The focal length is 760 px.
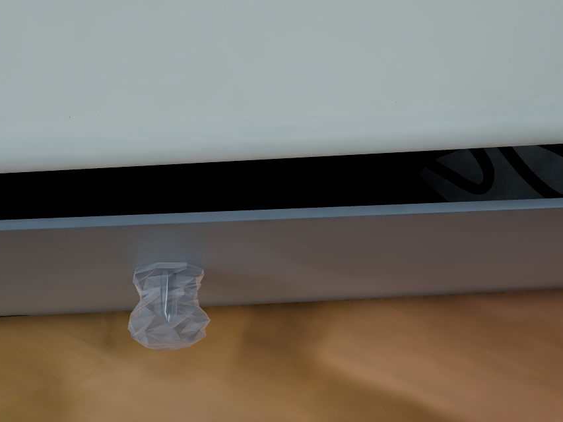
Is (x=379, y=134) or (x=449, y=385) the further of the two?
(x=449, y=385)

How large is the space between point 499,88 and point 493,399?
8.6 cm

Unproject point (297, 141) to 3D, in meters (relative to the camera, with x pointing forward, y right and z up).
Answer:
(0.130, 0.003, 0.012)

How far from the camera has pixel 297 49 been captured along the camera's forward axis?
136mm

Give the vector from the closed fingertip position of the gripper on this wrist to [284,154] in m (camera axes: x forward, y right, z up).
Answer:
(0.034, 0.005, 0.041)

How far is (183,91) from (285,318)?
8.0 centimetres

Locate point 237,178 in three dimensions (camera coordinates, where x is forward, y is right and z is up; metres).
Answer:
(0.166, -0.010, 0.007)

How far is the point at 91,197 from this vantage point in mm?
165

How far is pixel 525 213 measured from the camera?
5.69 inches

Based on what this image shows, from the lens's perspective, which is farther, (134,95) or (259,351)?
(259,351)

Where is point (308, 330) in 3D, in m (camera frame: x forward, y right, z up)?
(0.190, 0.007, -0.030)

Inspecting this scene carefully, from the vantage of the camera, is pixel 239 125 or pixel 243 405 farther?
pixel 243 405

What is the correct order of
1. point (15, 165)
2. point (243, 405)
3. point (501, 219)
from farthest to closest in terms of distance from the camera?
point (243, 405) > point (501, 219) > point (15, 165)

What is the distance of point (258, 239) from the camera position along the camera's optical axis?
5.79 inches

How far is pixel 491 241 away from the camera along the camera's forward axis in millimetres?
158

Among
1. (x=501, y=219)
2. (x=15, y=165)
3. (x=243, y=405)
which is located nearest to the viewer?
(x=15, y=165)

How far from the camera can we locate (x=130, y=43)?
5.30 inches

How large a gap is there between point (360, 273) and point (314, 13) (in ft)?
0.203

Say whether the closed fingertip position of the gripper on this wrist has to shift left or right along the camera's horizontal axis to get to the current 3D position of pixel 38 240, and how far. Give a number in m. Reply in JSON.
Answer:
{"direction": "left", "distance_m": 0.040}

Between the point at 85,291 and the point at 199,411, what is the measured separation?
4.0cm

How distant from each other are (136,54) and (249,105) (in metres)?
0.023

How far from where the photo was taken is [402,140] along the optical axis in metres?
0.132

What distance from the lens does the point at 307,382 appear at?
18.5 centimetres

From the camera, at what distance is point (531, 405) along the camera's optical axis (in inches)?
7.28

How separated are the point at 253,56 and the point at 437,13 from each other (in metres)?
0.036

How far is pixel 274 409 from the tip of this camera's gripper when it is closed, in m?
0.086
